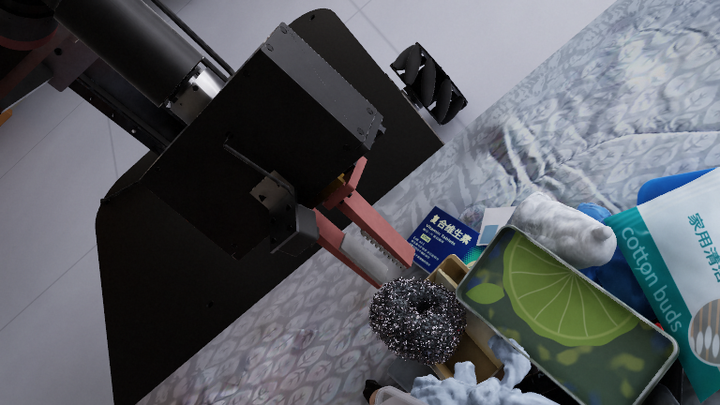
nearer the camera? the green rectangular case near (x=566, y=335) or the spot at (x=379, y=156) the green rectangular case near (x=566, y=335)
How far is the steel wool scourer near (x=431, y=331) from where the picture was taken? 21.1 inches
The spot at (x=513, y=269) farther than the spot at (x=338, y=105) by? 3.7 inches
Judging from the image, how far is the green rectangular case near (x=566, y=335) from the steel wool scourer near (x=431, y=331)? 3.7 inches
